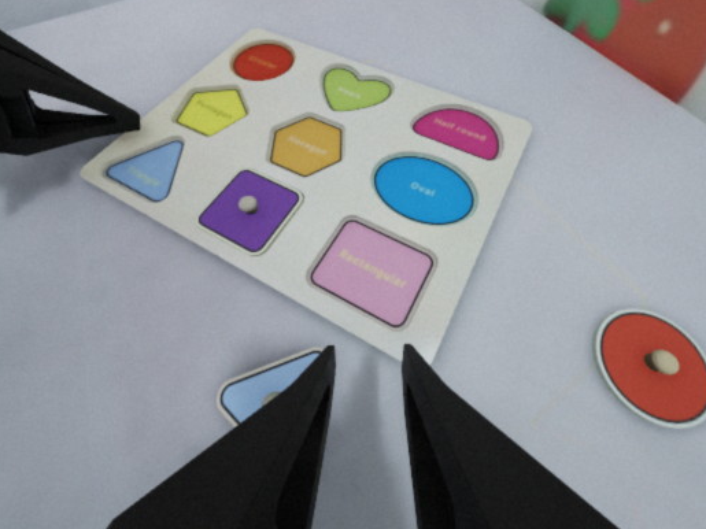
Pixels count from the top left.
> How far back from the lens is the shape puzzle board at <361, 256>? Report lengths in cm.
approximately 18.0 cm
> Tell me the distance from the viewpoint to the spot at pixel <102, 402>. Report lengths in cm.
approximately 15.8 cm
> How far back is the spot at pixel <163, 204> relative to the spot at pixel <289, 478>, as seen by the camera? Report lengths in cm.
approximately 12.4 cm
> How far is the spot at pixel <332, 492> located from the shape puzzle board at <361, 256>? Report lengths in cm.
approximately 13.4 cm
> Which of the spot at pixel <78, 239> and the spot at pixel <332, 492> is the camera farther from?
the spot at pixel <78, 239>
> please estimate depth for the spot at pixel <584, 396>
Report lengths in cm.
approximately 14.0 cm
